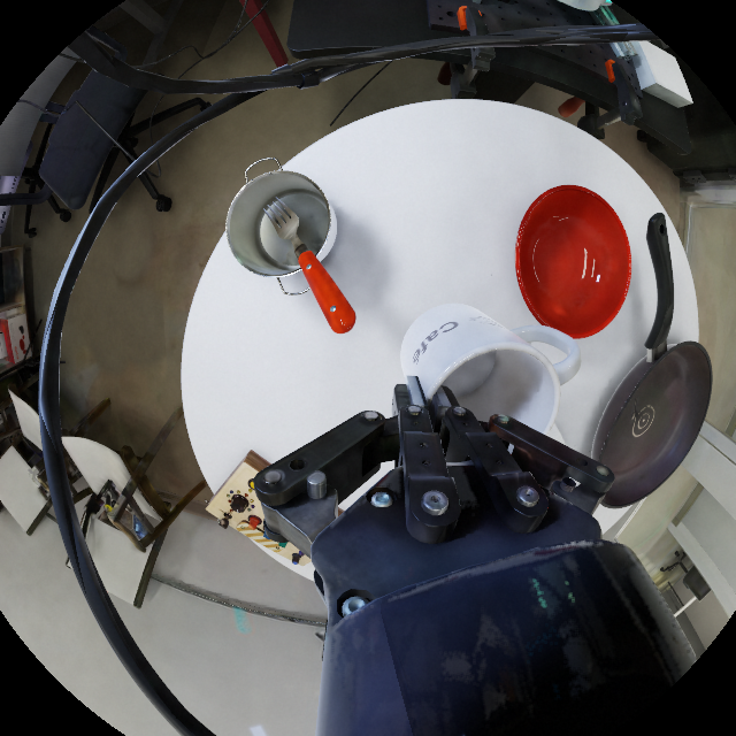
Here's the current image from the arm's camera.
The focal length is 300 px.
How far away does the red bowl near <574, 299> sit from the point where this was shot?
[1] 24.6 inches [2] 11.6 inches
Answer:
2
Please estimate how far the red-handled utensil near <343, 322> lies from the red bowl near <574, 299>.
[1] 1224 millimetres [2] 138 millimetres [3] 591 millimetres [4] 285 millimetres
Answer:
4
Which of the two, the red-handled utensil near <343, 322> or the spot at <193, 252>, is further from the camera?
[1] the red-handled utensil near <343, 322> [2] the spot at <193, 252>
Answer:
2
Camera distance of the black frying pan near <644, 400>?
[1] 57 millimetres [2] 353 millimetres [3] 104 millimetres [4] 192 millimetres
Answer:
2
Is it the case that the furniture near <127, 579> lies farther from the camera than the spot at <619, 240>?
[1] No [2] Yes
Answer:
2
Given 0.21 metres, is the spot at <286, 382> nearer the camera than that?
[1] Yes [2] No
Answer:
2
